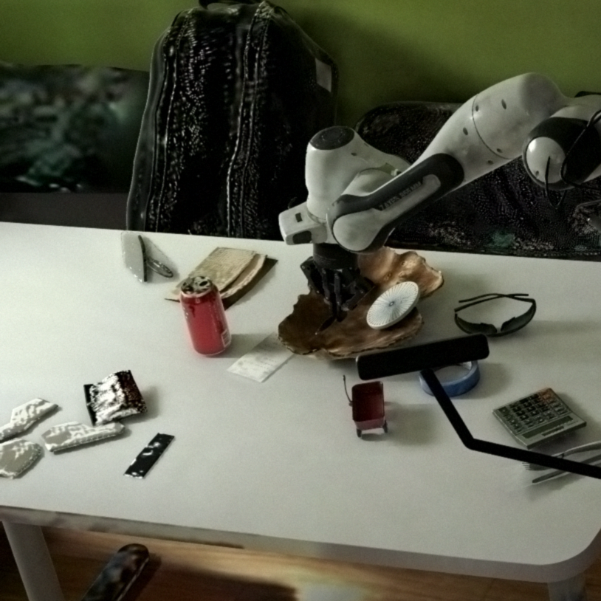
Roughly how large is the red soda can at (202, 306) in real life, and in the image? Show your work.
Actual size ≈ 13.2 cm
Edge pixels: (194, 277), (215, 354)
Apparent size = √((215 − 194)² + (354 − 277)²) = 80 px
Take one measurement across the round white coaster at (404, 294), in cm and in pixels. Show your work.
Actual size ≈ 10.3 cm
Edge pixels: (369, 325), (417, 285)
Apparent size = √((417 − 369)² + (325 − 285)²) = 62 px
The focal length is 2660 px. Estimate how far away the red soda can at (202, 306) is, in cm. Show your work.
Depth = focal length × actual size ÷ apparent size = 2660 × 13.2 ÷ 80 = 438.9 cm
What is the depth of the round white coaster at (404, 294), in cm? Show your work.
Depth = focal length × actual size ÷ apparent size = 2660 × 10.3 ÷ 62 = 441.9 cm
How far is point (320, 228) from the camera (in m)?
4.141
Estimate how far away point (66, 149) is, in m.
5.272
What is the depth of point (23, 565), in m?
4.852
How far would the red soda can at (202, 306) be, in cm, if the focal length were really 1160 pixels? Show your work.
Depth = focal length × actual size ÷ apparent size = 1160 × 13.2 ÷ 80 = 191.4 cm
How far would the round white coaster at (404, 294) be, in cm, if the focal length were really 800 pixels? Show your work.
Depth = focal length × actual size ÷ apparent size = 800 × 10.3 ÷ 62 = 132.9 cm
